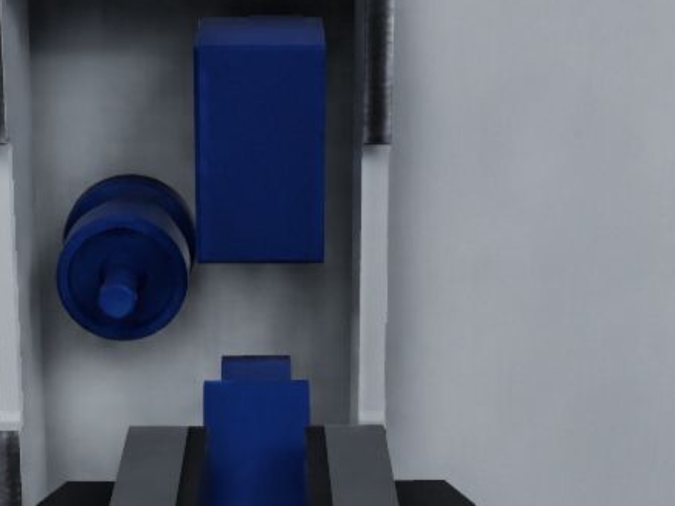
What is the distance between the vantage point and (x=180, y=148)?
0.202 m

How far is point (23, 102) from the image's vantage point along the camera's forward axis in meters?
0.193

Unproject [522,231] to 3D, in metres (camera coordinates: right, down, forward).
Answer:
(0.020, -0.002, 0.206)

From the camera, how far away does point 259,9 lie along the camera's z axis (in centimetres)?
19.8

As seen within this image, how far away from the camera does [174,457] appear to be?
0.153 m

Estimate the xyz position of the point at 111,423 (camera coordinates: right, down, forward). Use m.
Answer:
(-0.025, 0.019, 0.211)

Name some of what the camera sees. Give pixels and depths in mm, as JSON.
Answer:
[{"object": "small blue component", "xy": [123, 291], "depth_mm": 183}]

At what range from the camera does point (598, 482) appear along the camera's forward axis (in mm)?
215

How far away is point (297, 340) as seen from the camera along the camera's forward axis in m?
0.209

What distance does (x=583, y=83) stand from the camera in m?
0.201

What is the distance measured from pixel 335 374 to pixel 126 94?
3.9cm

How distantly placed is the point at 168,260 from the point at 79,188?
17 millimetres

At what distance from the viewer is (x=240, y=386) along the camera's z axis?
6.82 inches
